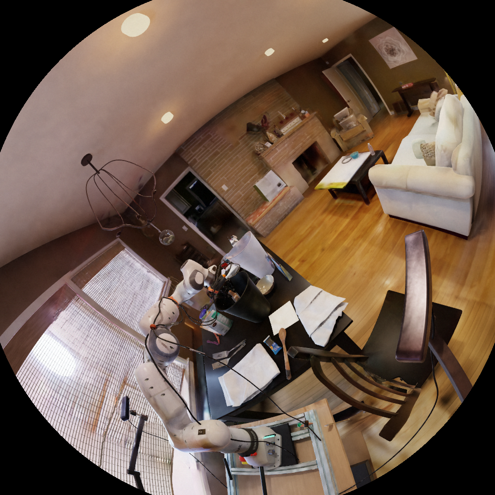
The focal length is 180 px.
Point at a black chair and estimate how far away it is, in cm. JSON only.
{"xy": [382, 344], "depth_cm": 68.7}
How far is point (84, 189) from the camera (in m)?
1.28
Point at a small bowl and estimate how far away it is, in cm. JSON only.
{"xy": [264, 282], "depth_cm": 129.8}
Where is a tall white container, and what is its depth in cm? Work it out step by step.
Pixel: (254, 253)
Edge pixels: (236, 243), (271, 274)
Size in the image = √((271 − 236)² + (274 − 243)²) = 47 px
Actual size ≈ 34.9 cm
Distance from the camera = focal length × actual size ÷ size in the image = 180 × 34.9 ÷ 47 = 133.7 cm
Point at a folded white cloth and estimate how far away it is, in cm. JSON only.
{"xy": [315, 321], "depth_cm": 77.5}
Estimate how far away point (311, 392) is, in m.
1.10
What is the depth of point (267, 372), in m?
0.76
